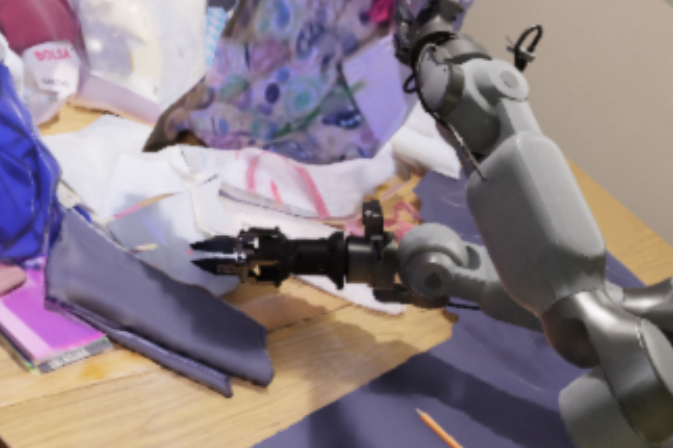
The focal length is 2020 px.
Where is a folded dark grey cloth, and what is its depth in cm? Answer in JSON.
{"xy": [171, 340], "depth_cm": 241.8}
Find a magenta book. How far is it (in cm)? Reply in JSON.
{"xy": [23, 309], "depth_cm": 232.6}
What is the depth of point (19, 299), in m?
2.34
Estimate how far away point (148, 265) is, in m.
2.52
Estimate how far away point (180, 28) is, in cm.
293.8
